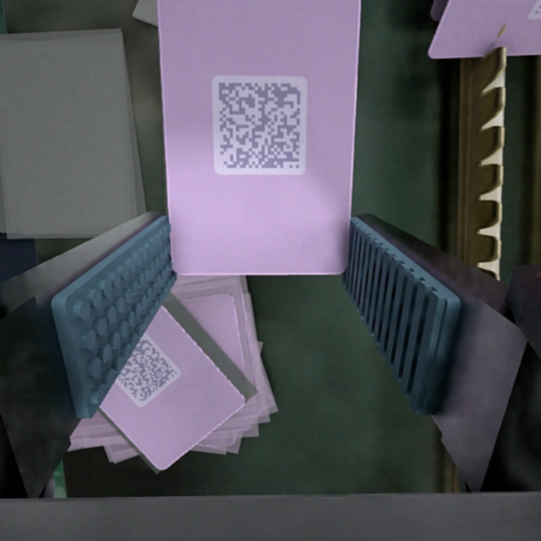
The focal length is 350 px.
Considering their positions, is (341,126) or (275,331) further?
(275,331)

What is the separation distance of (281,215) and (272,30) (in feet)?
0.160

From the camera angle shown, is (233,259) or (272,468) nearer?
(233,259)

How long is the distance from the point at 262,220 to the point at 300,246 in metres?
0.014

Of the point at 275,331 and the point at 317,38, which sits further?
the point at 275,331

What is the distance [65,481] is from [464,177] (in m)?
0.255

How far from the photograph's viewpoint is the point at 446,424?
5.4cm

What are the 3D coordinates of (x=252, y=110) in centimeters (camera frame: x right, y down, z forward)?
(-0.5, -4.5, 9.6)

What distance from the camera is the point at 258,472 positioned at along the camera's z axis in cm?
19.0

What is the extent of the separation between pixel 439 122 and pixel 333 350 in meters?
0.126

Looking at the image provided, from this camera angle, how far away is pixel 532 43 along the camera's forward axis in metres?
0.130

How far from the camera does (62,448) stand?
0.052m

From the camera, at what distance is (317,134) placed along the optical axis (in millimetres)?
98

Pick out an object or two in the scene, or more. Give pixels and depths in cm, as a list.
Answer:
- wooden slotted rack (483, 106): 13.7 cm

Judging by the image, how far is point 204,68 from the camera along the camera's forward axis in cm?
9.4

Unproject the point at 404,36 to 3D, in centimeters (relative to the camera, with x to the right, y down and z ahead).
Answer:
(6.5, -11.3, 16.7)

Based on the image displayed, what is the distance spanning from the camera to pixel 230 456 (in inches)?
7.45

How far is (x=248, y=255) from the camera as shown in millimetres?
104
